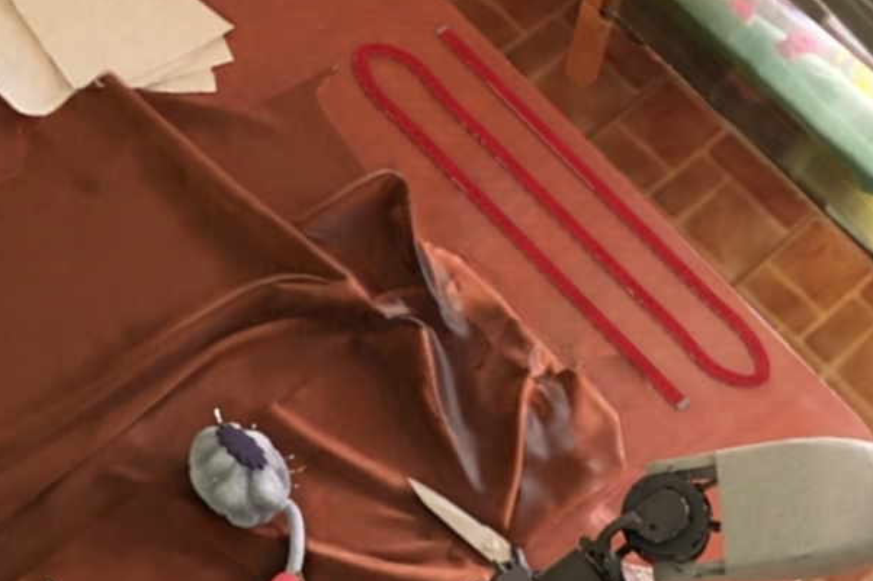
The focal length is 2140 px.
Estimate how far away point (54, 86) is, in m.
1.990
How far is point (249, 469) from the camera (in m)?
1.788
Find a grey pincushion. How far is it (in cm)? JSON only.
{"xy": [222, 468], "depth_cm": 178.4}
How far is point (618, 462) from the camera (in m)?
1.932
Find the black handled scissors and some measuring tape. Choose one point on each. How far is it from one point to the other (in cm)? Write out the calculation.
Black handled scissors: at (461, 519), depth: about 187.5 cm
Measuring tape: at (564, 283), depth: about 200.3 cm
Offset in the image plane: about 23.4 cm
Depth offset = 200.3 - 187.5 = 12.8 cm
Distance = sqrt(offset in the image plane^2 + depth offset^2) = sqrt(23.4^2 + 12.8^2) = 26.7 cm
